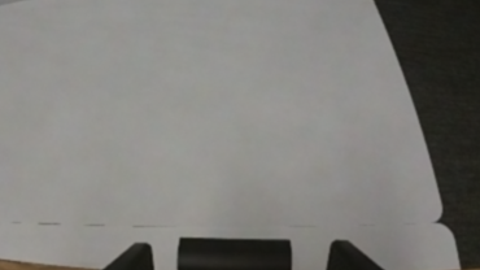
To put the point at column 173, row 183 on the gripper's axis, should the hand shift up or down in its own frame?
down
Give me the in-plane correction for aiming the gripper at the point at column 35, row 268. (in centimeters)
8.9 to the left, 1.2 down
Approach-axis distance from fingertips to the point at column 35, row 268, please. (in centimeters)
0.9
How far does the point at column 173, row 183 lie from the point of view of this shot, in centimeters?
51.6
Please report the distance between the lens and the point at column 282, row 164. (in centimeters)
53.8
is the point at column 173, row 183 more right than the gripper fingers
no
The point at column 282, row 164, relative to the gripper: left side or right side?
right
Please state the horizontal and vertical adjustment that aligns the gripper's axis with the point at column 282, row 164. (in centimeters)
5.5 to the right, 10.5 down
